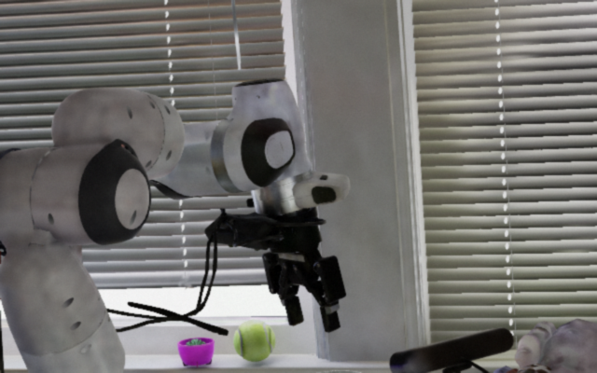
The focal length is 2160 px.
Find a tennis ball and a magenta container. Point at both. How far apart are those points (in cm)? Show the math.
Tennis ball: at (256, 348), depth ≈ 324.9 cm
Magenta container: at (205, 353), depth ≈ 326.3 cm
Gap in the image plane ≈ 7.7 cm
Depth gap = 326.3 - 324.9 = 1.4 cm
Straight-line distance = √(gap in the image plane² + depth gap²) = √(7.7² + 1.4²) = 7.8 cm
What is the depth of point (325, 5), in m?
3.165
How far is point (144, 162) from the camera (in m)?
2.542
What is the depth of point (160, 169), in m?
2.579
